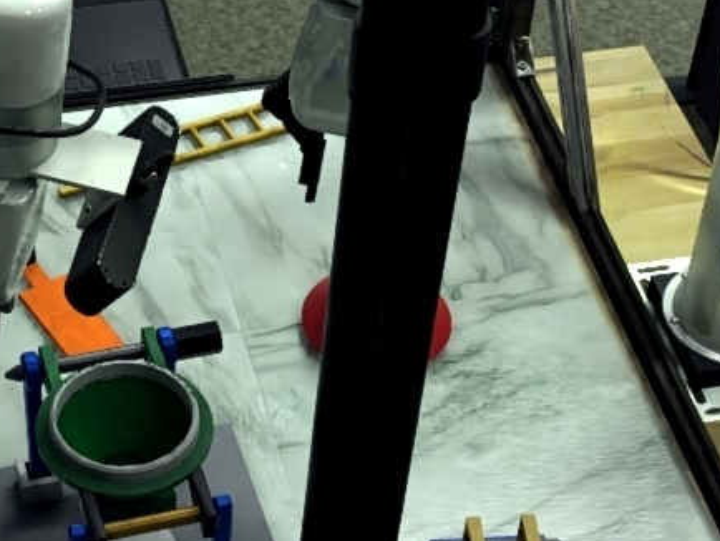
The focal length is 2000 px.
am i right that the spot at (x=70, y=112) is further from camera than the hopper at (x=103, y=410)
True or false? True.
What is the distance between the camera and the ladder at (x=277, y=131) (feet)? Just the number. 6.1
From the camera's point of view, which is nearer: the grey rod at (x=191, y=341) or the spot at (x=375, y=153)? spot at (x=375, y=153)
